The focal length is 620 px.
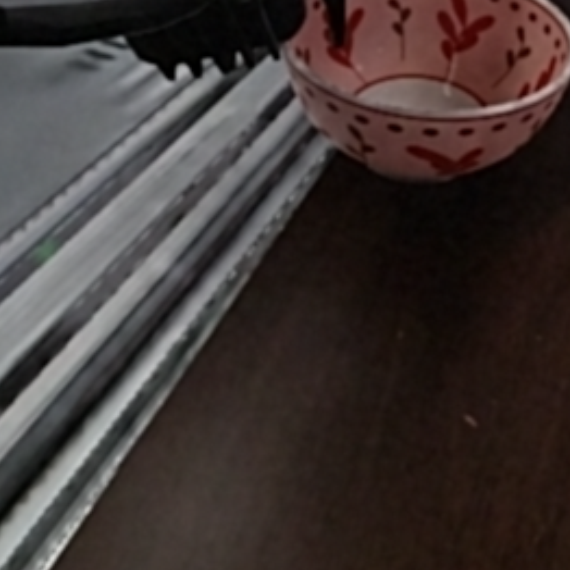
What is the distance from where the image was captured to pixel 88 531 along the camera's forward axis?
0.176 metres

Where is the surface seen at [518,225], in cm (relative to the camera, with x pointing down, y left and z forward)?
(-2.4, -9.0, 22.4)

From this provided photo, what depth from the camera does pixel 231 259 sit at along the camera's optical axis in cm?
24.5

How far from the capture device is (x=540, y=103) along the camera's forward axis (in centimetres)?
18.4

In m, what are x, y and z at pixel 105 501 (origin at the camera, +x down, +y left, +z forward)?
(0.051, 0.043, 0.180)

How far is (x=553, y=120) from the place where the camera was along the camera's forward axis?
26.0 centimetres

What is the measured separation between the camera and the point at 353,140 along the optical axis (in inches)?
8.07

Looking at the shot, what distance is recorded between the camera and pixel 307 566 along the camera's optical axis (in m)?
0.165

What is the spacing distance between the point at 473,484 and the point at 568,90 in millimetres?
200

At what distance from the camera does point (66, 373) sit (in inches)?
8.02

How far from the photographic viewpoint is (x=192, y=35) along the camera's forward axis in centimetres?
11.3

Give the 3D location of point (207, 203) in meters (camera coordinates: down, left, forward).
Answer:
(-0.034, 0.028, 0.243)

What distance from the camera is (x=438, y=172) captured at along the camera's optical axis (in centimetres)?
21.0

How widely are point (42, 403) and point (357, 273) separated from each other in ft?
0.332

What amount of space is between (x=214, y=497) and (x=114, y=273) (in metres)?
0.092

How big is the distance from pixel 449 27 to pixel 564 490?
0.634 ft
